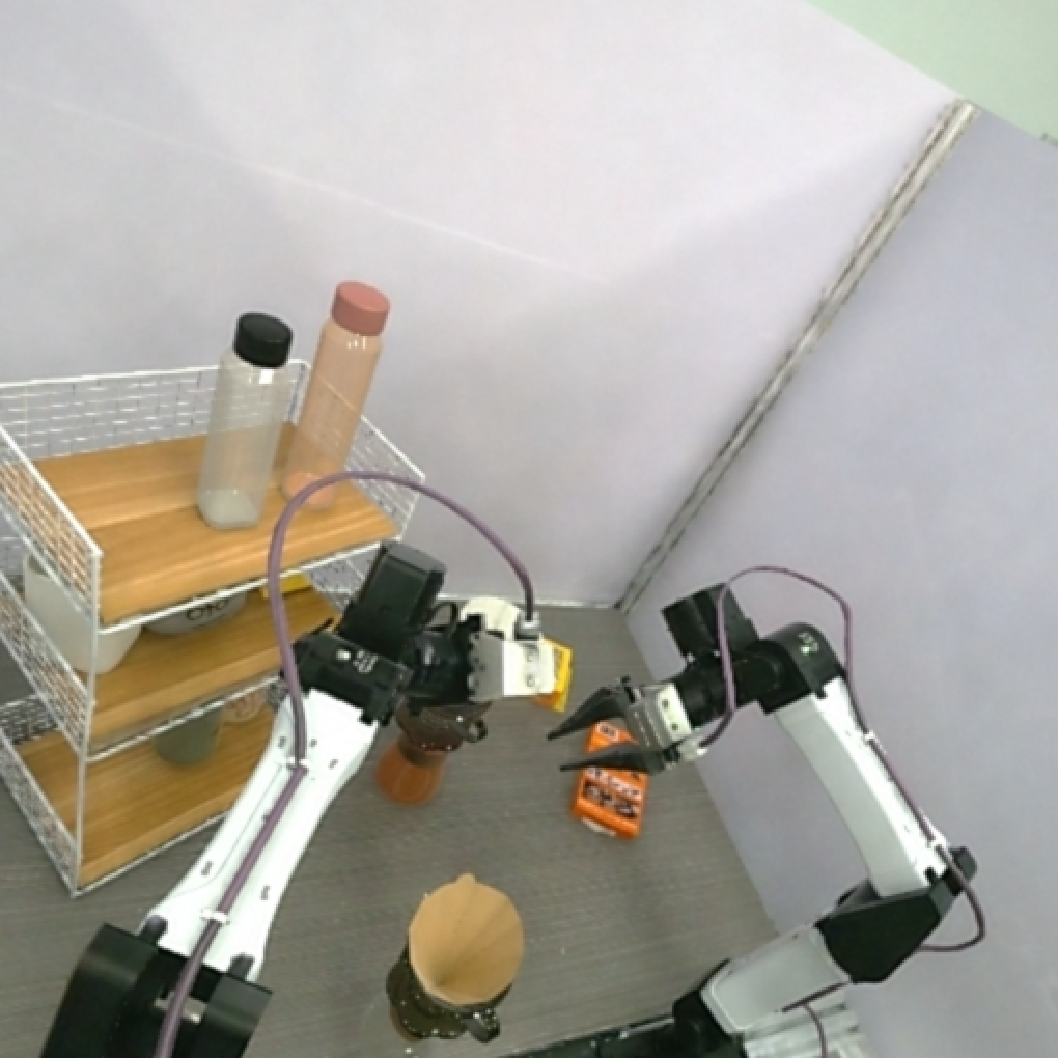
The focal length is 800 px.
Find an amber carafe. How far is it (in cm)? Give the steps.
Position in the image: (401, 762)
Endpoints: (379, 757), (439, 784)
Span in the image = √((439 − 379)² + (784 − 757)²) = 66 px
Actual span ≈ 8.6 cm
Depth = focal length × actual span / span in the image = 800 × 8.6 / 66 = 104.2 cm
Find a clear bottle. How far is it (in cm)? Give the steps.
Position in the image: (235, 488)
Endpoints: (207, 434), (275, 448)
Span in the image = √((275 − 207)² + (448 − 434)²) = 69 px
Actual span ≈ 5.4 cm
Depth = focal length × actual span / span in the image = 800 × 5.4 / 69 = 62.6 cm
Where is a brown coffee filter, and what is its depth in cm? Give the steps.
Position in the image: (476, 905)
Endpoints: (437, 890), (495, 995)
Span in the image = √((495 − 437)² + (995 − 890)²) = 120 px
Actual span ≈ 10.3 cm
Depth = focal length × actual span / span in the image = 800 × 10.3 / 120 = 68.7 cm
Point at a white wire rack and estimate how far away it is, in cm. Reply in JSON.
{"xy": [54, 498], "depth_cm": 55.4}
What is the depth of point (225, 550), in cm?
67.9
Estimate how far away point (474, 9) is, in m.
0.787
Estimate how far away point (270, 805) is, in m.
0.465
